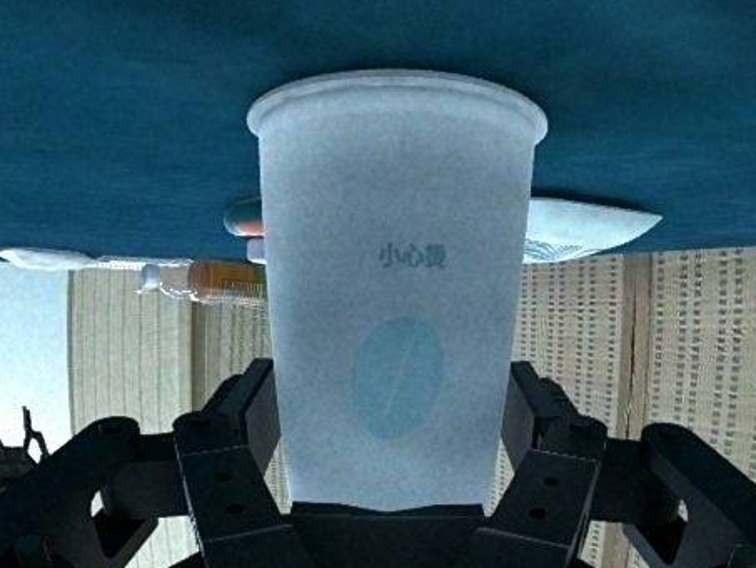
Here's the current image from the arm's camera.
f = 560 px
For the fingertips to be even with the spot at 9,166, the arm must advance 4.5 cm.
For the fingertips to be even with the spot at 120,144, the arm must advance 2.5 cm.
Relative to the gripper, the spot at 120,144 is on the left.
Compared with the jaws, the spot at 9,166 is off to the left.
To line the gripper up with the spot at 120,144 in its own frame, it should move 8.6 cm left and 7.1 cm up.
